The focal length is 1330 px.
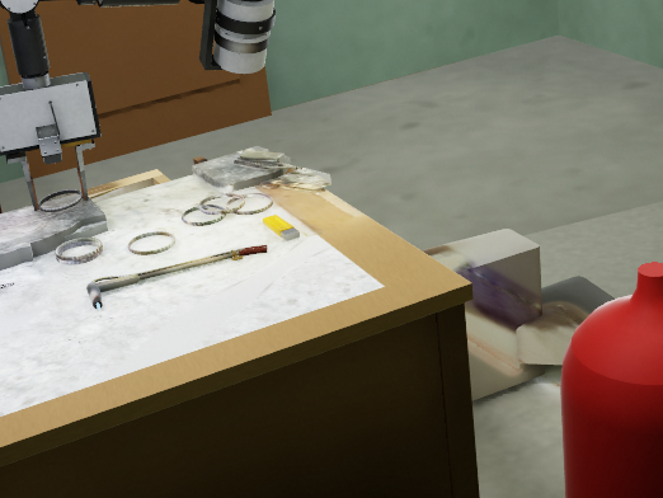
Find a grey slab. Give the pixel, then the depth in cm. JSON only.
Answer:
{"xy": [243, 177], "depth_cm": 194.8}

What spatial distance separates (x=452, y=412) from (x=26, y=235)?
2.052 ft

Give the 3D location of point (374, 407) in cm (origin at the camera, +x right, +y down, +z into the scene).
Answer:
(5.1, 19.0, 159.9)

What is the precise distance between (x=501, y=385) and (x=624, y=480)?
0.772 m

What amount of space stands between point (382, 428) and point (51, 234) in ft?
1.753

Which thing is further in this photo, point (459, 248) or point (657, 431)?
point (459, 248)

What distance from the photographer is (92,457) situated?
1.442 m

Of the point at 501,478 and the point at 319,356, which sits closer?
the point at 319,356

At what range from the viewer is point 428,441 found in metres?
1.657

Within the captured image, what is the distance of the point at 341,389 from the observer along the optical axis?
156.7cm

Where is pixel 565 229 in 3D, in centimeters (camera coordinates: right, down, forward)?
(61.8, -5.2, 348.9)

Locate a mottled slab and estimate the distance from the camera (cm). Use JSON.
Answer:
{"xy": [286, 181], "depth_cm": 193.1}

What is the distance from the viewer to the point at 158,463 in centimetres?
148.3

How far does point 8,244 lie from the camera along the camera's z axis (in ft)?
5.870

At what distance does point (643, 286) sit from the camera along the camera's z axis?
6.549ft

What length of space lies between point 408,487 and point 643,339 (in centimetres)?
50.6

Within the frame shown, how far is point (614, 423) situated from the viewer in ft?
6.491

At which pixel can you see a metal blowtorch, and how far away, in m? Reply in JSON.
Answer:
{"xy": [243, 252], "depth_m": 1.724}

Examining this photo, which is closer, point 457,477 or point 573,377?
point 457,477

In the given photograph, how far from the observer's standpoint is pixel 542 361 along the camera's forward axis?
275.7 centimetres
